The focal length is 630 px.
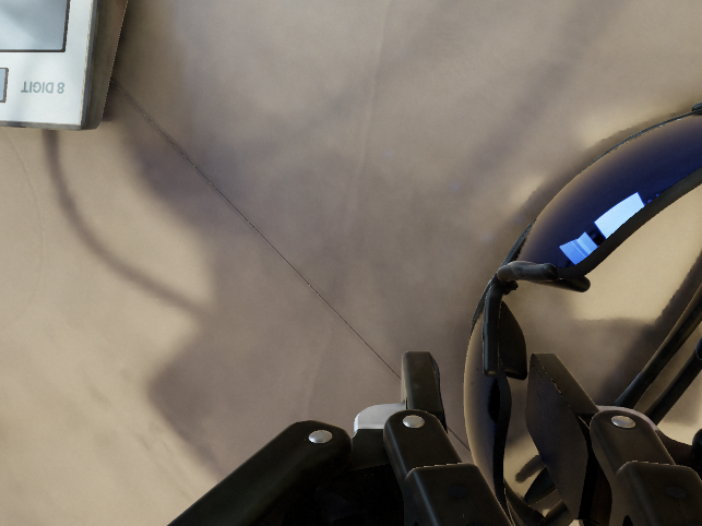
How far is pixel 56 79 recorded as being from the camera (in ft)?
0.670

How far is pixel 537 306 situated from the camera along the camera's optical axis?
0.182 meters

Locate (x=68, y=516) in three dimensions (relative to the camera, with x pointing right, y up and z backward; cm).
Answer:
(-12.9, -11.6, -28.7)

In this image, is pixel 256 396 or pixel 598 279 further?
pixel 256 396

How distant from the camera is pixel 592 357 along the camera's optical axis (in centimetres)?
17.9

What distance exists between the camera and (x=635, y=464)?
98 millimetres

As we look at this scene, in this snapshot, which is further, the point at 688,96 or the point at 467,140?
the point at 467,140

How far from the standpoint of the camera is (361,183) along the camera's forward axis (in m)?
0.197

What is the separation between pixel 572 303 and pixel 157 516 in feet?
0.635

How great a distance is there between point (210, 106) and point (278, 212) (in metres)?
0.041

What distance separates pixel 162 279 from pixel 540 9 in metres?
0.155

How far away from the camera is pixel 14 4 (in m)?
0.212

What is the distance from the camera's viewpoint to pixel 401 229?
195mm

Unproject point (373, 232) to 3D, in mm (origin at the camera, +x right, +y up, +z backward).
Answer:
(7, 9, -199)

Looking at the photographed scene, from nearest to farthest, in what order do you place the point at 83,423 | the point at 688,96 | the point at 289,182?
the point at 688,96 < the point at 289,182 < the point at 83,423

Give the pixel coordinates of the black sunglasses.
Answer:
(618, 211)

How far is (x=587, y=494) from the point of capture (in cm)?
12.2

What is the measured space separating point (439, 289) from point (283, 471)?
101 mm
